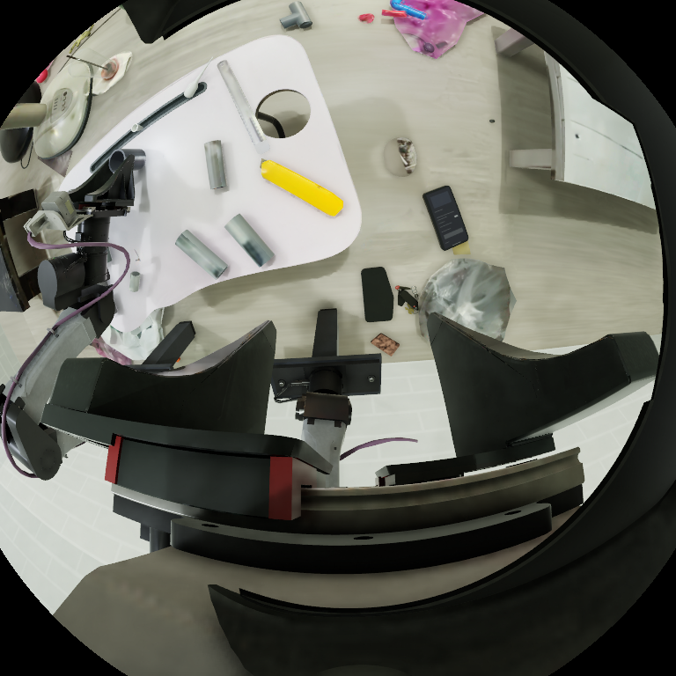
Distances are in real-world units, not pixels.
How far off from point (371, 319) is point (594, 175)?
0.68 m

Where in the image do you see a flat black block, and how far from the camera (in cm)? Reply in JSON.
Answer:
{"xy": [373, 299], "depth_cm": 73.3}

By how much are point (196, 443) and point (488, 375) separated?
89 millimetres

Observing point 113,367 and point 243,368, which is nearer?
point 113,367

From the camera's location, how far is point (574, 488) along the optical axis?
0.03 metres

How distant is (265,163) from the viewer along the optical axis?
333mm

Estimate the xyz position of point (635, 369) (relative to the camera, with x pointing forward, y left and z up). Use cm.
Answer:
(2.9, -5.5, -0.6)

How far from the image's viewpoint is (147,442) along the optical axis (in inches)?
1.25

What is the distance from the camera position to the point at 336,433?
0.37 meters

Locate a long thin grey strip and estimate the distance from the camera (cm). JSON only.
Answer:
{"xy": [260, 138], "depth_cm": 32.2}

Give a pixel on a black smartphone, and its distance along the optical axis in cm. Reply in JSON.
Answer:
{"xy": [452, 223], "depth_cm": 61.5}

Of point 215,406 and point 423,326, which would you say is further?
point 423,326

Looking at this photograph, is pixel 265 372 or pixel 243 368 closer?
pixel 243 368

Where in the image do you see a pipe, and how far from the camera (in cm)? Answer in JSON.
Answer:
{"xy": [213, 160], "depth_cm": 31.5}

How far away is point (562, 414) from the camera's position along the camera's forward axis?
48 millimetres

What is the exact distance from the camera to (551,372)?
2.05 inches

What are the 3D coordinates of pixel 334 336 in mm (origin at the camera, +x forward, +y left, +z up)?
(627, 7, 3)

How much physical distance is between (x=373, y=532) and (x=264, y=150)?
44.5 cm

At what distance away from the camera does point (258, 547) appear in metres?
0.02

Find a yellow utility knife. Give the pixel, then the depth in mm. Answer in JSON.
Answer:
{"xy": [290, 180], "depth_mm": 349}

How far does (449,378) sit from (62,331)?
1.545 feet

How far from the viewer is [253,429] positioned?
0.377 ft
